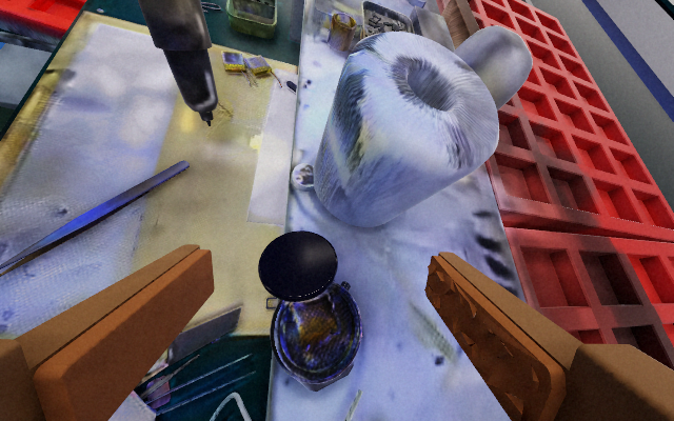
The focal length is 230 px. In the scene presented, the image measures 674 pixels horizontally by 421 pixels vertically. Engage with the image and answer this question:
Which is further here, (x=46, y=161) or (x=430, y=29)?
(x=430, y=29)

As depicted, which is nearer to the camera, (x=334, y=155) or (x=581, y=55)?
(x=334, y=155)

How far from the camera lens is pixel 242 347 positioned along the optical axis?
18.1 centimetres

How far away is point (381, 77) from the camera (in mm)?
89

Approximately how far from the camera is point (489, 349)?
0.04 meters

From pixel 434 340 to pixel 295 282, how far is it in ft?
0.33

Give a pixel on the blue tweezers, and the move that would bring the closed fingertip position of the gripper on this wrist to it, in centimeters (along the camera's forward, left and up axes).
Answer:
(43, 243), offset (9.8, 19.9, -0.6)

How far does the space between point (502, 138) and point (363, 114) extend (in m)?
0.30

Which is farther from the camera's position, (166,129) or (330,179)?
(166,129)

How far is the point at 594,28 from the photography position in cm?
83.3

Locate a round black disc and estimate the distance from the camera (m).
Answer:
(285, 265), 0.128 m

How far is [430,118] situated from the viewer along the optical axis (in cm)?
8.9

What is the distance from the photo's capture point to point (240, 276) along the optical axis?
7.76 inches

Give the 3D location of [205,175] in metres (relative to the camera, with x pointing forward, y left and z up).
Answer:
(0.221, 0.125, 0.034)

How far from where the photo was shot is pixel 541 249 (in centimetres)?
22.6

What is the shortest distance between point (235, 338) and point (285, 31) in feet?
1.28

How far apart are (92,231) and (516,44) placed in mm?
363

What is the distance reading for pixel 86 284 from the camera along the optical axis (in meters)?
0.17

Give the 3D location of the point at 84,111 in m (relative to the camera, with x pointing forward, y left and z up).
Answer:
(0.210, 0.228, 0.090)

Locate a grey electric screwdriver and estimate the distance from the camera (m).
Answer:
(184, 37), 0.154 m
